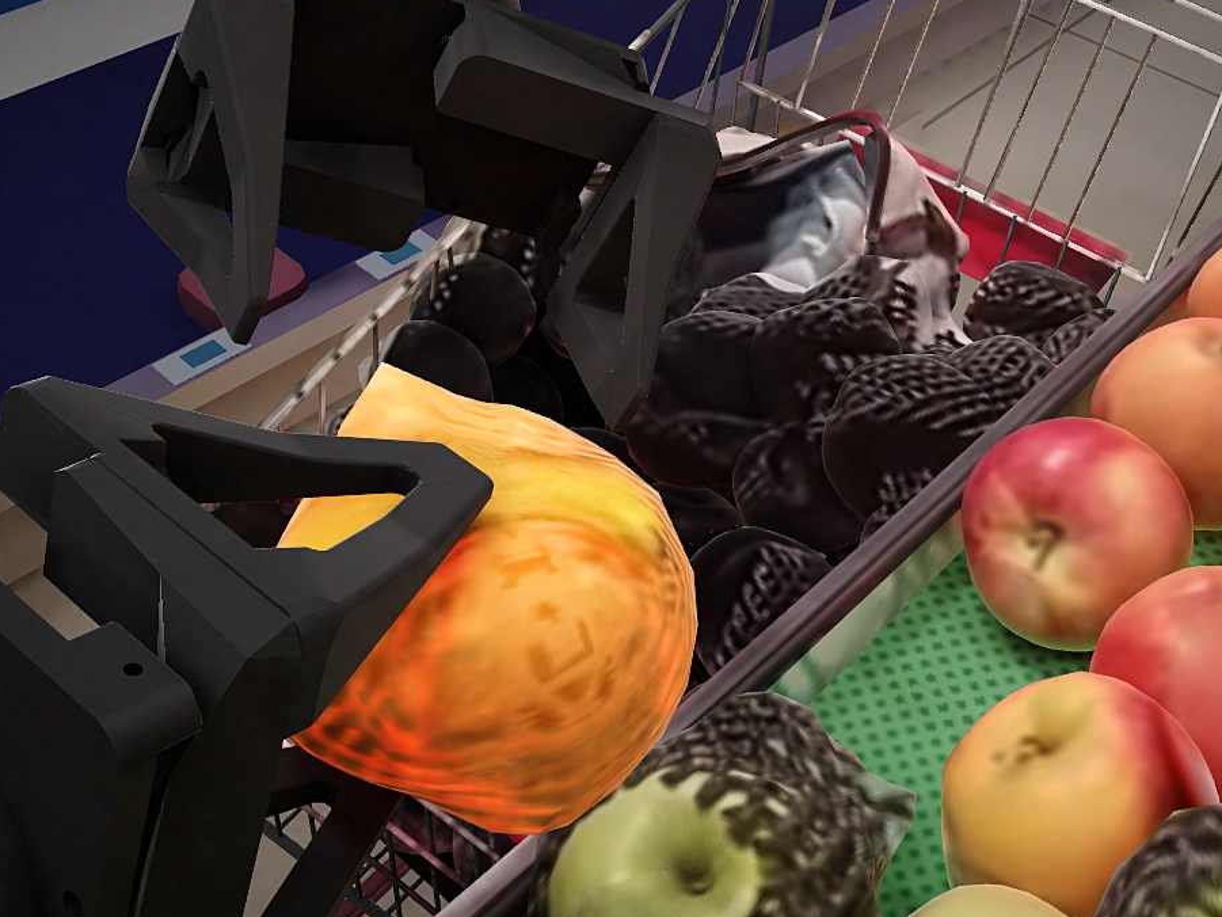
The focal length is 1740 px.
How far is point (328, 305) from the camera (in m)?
1.81
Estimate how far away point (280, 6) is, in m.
0.39
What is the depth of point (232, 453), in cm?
27.5
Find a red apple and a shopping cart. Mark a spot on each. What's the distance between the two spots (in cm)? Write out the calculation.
Red apple: at (1042, 524), depth ≈ 55.7 cm
Shopping cart: at (1028, 232), depth ≈ 121.3 cm
Difference across the image ≈ 18.1 cm
Depth difference = 121.3 - 55.7 = 65.6 cm
Distance = sqrt(difference across the image^2 + depth difference^2) = sqrt(18.1^2 + 65.6^2) = 68.1 cm
